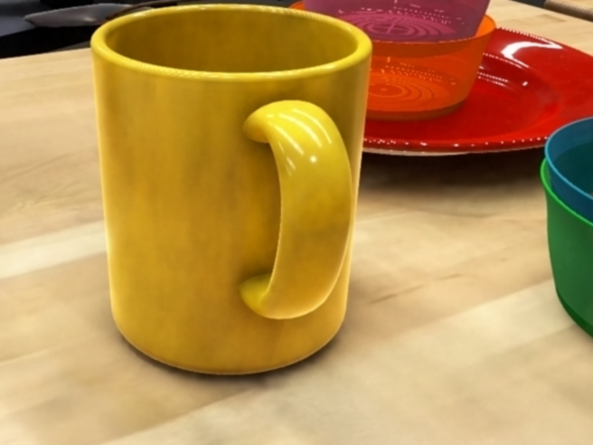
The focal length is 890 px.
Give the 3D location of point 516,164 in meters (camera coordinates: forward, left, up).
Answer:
(0.454, -0.112, 0.030)

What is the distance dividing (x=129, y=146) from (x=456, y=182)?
0.215 m

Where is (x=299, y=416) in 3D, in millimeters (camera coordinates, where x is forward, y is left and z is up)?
(270, -1, -58)

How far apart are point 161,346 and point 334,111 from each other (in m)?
0.093

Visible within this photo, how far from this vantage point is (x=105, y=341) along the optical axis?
300 millimetres

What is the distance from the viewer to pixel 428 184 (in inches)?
16.79

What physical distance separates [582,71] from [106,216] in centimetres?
34.9

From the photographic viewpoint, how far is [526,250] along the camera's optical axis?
1.217 ft

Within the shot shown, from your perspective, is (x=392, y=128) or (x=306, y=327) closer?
(x=306, y=327)

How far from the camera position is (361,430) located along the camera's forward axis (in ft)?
0.870

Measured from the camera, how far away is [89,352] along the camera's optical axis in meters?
0.294

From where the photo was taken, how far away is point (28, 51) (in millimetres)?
951

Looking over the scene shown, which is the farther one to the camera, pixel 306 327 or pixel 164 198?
pixel 306 327

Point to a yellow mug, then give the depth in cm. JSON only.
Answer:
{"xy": [240, 100], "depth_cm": 23.9}

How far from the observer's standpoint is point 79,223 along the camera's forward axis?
1.231 ft

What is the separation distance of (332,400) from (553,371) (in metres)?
0.075

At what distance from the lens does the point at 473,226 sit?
0.388 meters

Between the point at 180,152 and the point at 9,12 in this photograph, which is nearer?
the point at 180,152
